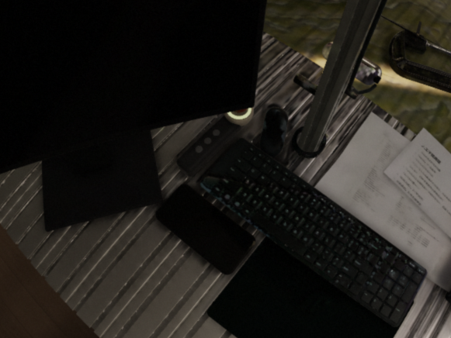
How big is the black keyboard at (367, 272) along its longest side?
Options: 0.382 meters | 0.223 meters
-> 0.382 meters
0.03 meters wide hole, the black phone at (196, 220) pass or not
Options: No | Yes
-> No
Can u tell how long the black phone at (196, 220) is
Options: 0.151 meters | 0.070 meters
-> 0.151 meters
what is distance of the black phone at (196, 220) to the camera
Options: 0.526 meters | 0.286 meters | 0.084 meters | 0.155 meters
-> 0.526 meters
